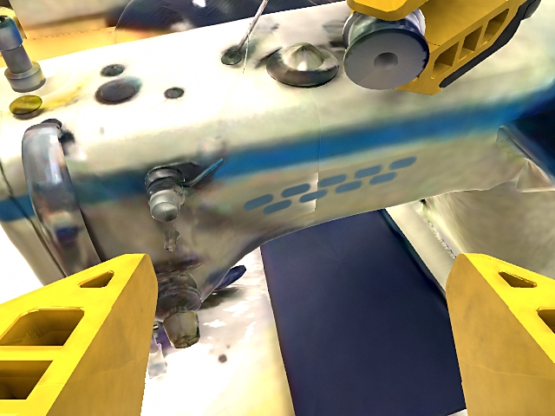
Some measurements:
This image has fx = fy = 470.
true distance the spot at (12, 332) to the spot at (402, 34): 105 mm
true distance the spot at (81, 337) to the spot at (379, 169): 190 mm
true distance the spot at (391, 396) to the spot at (386, 162): 191 mm
distance camera to the spot at (386, 162): 238 mm
camera depth of the spot at (402, 34): 115 mm
